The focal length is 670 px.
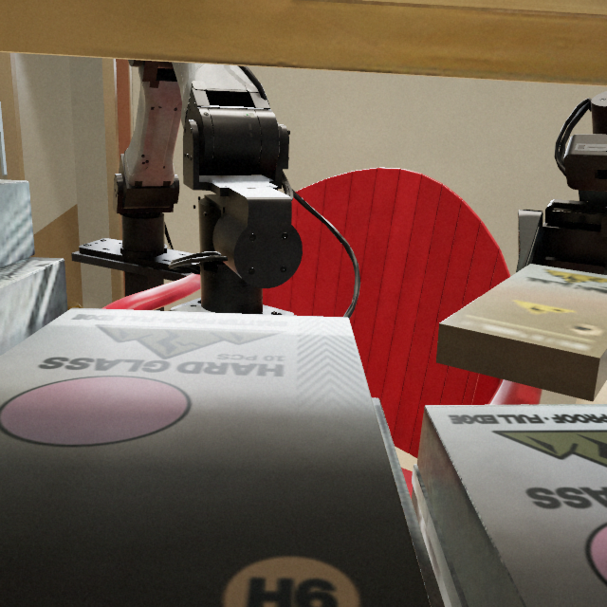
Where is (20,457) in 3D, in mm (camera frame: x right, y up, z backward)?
(-47, -26, -112)

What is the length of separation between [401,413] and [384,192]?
1.005 feet

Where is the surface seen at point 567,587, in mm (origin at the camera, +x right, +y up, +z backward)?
(46, -50, -118)

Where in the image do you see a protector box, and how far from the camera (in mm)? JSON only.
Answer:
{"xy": [556, 340], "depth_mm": 382}

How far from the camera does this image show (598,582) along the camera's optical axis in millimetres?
120

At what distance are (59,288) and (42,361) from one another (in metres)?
0.059

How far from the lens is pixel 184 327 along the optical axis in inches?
7.81

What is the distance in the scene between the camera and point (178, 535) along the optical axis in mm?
91

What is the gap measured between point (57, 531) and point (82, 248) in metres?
0.990

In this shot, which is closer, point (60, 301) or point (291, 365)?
point (291, 365)

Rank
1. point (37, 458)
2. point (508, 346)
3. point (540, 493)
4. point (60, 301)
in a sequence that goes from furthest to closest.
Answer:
point (508, 346)
point (60, 301)
point (540, 493)
point (37, 458)

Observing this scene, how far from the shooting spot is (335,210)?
0.955m

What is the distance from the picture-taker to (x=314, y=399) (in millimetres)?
144

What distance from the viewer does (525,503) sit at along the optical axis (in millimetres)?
147

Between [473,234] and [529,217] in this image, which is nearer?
[529,217]

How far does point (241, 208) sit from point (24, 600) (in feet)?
1.484

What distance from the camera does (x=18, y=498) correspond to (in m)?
0.099

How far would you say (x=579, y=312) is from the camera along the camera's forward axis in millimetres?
431
